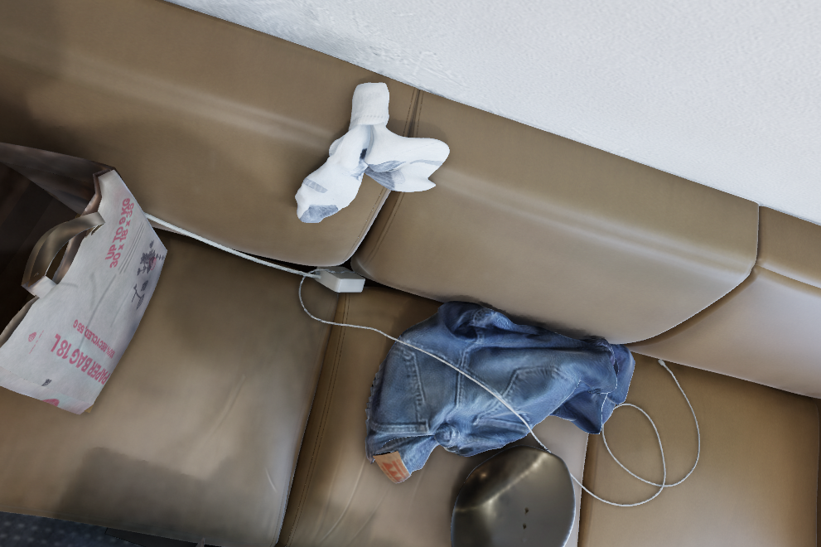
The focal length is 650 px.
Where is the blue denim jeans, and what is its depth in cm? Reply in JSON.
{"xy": [526, 352], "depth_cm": 118.5}
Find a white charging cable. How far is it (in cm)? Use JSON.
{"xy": [663, 485], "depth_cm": 134.0}
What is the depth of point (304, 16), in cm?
81.3
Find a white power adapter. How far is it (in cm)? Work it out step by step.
Pixel: (349, 283)
Edge pixels: (316, 280), (364, 283)
Apparent span = sqrt((364 - 316)**2 + (283 - 280)**2) = 48 px
True span ~ 9.3 cm
Distance from the camera = focal length * true span / apparent span = 650 * 9.3 / 48 = 125.9 cm
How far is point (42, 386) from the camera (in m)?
0.880
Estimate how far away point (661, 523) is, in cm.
133.3
